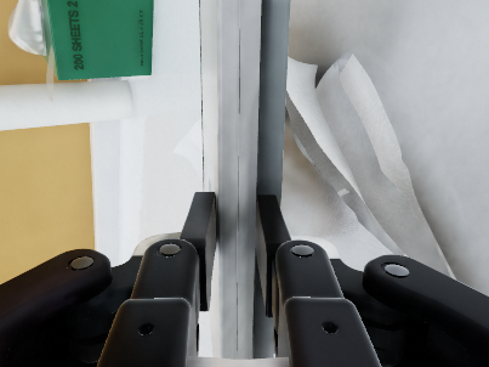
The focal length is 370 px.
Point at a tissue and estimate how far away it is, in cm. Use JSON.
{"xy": [29, 28], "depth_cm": 41.4}
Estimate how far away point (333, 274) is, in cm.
7.7
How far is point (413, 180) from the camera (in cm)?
18.3
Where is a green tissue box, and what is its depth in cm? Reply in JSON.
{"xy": [108, 41], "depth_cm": 43.1}
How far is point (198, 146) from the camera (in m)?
0.32
